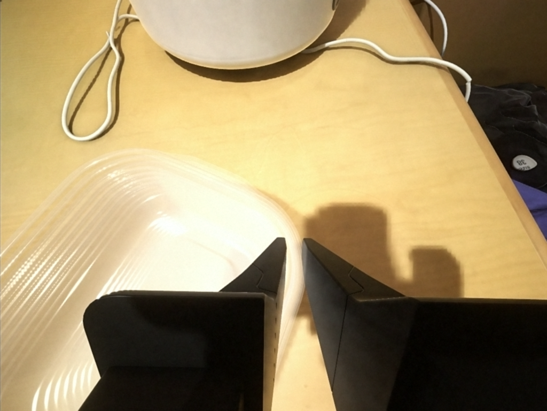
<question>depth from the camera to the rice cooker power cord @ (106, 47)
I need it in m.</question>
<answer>0.303 m</answer>
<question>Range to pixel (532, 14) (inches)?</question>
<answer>18.1 in</answer>
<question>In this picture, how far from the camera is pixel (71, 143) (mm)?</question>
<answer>255 mm</answer>
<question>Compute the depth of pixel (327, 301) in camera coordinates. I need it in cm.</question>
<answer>7.0 cm</answer>
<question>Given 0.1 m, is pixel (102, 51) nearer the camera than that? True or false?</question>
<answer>false</answer>
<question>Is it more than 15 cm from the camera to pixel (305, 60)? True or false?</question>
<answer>true</answer>
